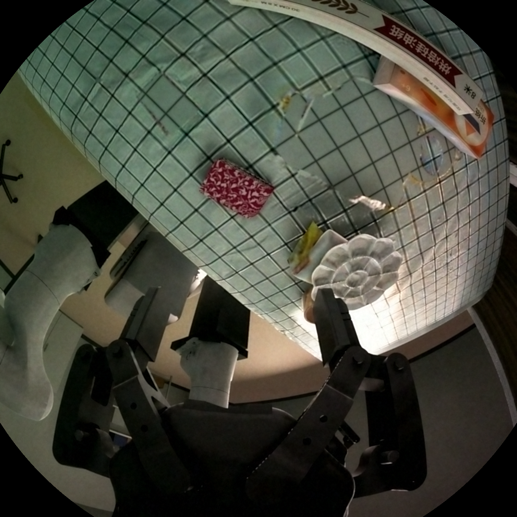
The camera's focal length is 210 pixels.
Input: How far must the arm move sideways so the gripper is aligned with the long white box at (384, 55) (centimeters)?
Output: right by 15.3 centimeters
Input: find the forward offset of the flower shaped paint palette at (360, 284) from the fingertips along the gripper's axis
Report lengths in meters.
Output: 0.167 meters
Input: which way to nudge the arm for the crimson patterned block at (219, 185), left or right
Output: left
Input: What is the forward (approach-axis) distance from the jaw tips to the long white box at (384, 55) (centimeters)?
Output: 15.4 centimeters
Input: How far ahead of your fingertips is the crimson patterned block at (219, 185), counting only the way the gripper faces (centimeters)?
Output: 20.6 centimeters
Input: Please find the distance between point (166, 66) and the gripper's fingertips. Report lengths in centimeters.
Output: 30.7 centimeters
